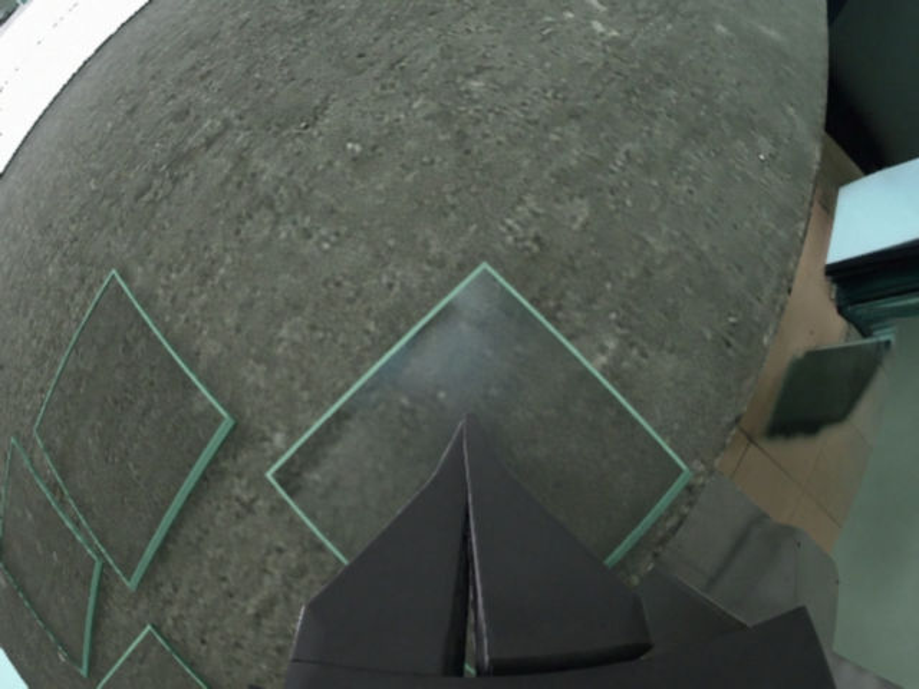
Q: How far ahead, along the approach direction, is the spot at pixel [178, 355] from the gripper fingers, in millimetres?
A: Looks like 19 millimetres.
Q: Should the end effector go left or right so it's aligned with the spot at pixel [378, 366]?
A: Left for the spot at pixel [378, 366].
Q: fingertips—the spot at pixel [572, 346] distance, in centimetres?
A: About 4.1 centimetres from the spot at pixel [572, 346].
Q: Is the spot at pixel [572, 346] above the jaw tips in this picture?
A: Yes.
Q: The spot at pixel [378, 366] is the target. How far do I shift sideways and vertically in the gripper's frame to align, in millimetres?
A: Go 28 millimetres left and 11 millimetres up.
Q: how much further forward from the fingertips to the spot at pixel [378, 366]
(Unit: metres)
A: 0.016 metres more.
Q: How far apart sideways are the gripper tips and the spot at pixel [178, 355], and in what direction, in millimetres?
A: It comes to 108 millimetres left.
